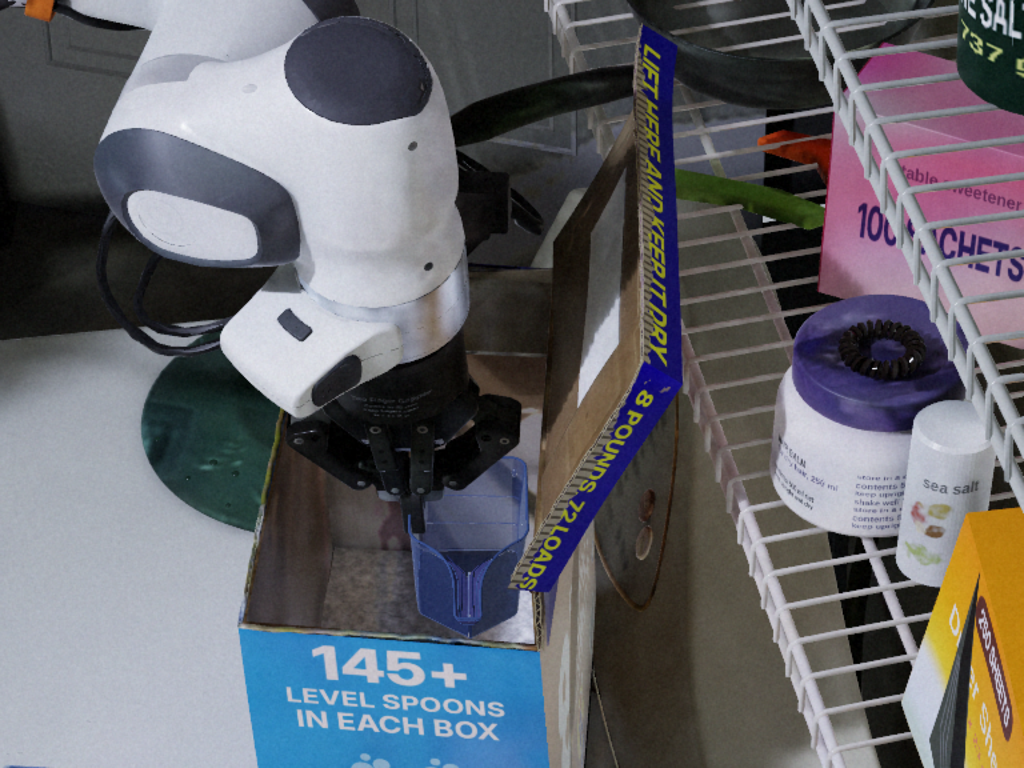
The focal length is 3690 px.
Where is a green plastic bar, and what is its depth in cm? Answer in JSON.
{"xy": [686, 187], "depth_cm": 210.0}
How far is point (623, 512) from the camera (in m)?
2.262
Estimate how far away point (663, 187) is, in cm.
191.0
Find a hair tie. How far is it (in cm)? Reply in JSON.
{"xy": [851, 338], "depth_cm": 183.8}
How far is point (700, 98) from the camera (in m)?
3.818
